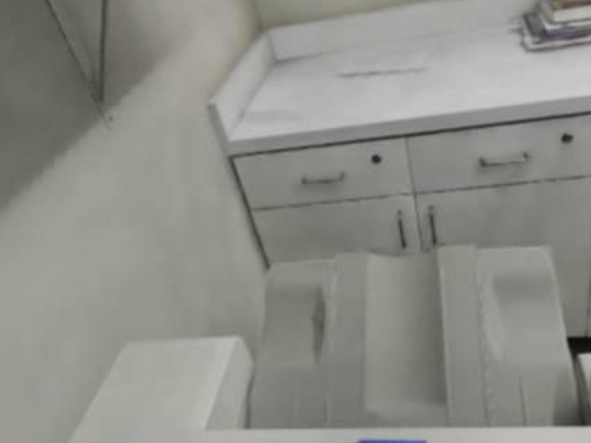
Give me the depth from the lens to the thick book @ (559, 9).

1.44 m

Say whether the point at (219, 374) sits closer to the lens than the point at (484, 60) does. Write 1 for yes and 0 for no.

1

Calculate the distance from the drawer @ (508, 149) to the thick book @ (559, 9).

0.46 m

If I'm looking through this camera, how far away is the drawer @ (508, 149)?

1.29 m

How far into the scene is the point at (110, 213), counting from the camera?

0.98 m

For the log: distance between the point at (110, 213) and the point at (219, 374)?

0.49 m

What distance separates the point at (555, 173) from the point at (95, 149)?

1.01 m

